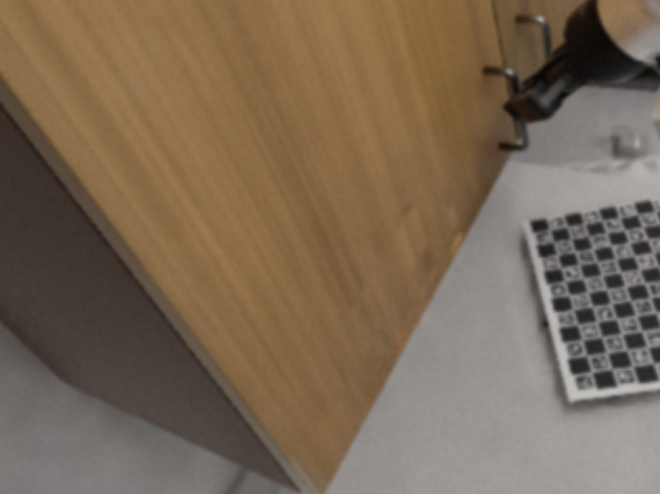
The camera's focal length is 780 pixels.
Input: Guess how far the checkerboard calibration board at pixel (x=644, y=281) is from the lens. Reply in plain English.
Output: In this image, the depth of the checkerboard calibration board at pixel (x=644, y=281) is roughly 4.2 feet.
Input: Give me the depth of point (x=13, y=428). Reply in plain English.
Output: The estimated depth of point (x=13, y=428) from the camera is 2.7 feet.
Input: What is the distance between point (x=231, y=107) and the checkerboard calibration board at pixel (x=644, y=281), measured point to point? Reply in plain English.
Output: In the real scene, point (x=231, y=107) and the checkerboard calibration board at pixel (x=644, y=281) are separated by 3.3 feet, point to point.
